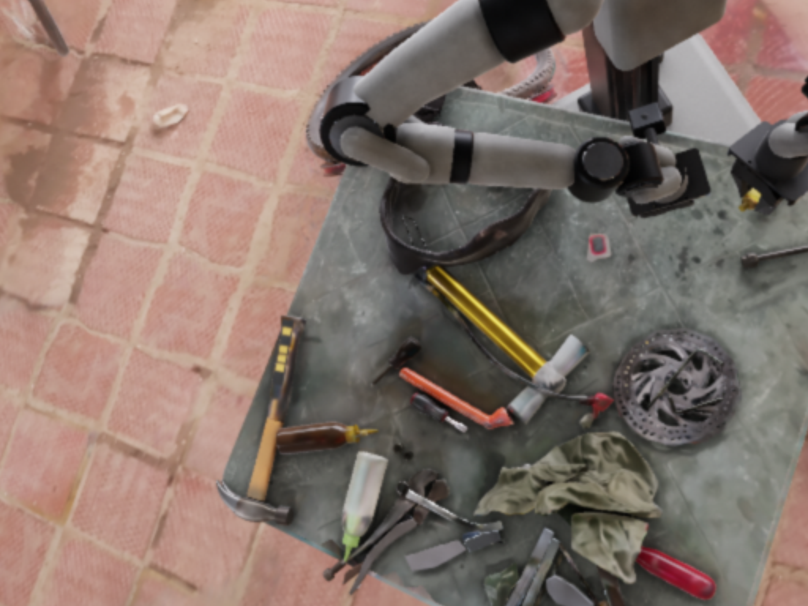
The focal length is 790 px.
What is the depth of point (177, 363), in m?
2.17
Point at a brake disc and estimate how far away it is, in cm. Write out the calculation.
Location: (662, 371)
Edge pixels: (622, 382), (738, 382)
Apparent span = 738 − 622 = 116 px
Actual span ≈ 15.2 cm
Distance = focal length × actual span / apparent span = 790 × 15.2 / 116 = 103.5 cm
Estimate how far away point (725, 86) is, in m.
1.68
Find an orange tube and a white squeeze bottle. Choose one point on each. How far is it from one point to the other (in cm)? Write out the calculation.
Orange tube: pixel (439, 393), depth ≈ 119.8 cm
White squeeze bottle: pixel (371, 475), depth ≈ 117.2 cm
Gap in the image plane ≈ 15.7 cm
Depth gap = 119.8 − 117.2 = 2.6 cm
Total distance = √(gap in the image plane² + depth gap²) = √(15.7² + 2.6²) = 15.9 cm
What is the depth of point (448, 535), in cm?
115.7
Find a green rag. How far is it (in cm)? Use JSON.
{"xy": [591, 499], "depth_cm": 104.0}
